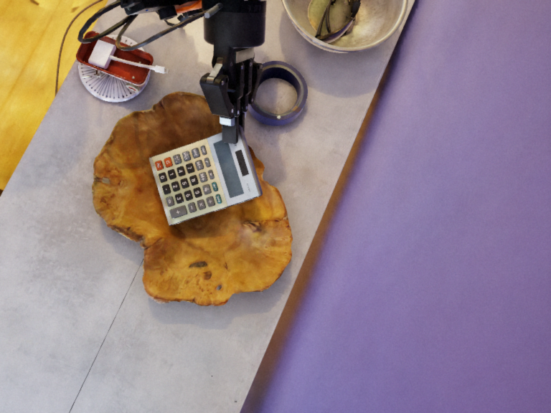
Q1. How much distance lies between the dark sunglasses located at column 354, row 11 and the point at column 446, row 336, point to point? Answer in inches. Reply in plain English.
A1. About 23.1 in, straight-line.

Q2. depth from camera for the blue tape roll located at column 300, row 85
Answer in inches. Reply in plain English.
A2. Maybe 26.7 in.

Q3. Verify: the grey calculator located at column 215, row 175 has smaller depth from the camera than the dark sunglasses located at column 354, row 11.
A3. Yes

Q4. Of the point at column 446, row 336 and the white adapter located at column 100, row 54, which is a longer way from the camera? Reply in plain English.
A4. The white adapter located at column 100, row 54 is deeper.

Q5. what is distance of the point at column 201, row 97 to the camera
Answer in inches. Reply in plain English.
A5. Its depth is about 24.9 in.

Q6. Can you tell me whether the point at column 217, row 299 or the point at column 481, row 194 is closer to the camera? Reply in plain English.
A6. The point at column 481, row 194 is nearer the lens.

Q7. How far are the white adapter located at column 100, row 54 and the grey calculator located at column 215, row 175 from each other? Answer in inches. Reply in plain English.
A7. Straight line: 9.5 in.

